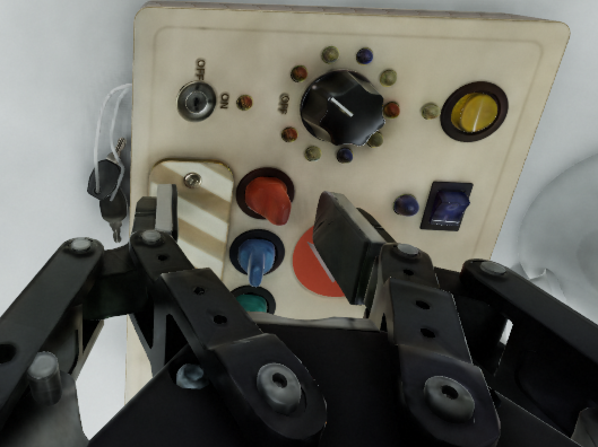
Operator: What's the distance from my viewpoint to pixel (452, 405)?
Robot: Roughly 8.2 cm
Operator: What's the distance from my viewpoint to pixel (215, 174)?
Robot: Roughly 17.3 cm
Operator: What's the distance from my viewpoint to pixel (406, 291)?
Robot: Roughly 11.3 cm
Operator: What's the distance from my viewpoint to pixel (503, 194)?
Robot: Roughly 21.5 cm
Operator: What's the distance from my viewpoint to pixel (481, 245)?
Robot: Roughly 22.5 cm
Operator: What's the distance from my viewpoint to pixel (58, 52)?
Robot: Roughly 16.2 cm
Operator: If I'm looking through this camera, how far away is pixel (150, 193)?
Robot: Roughly 16.9 cm
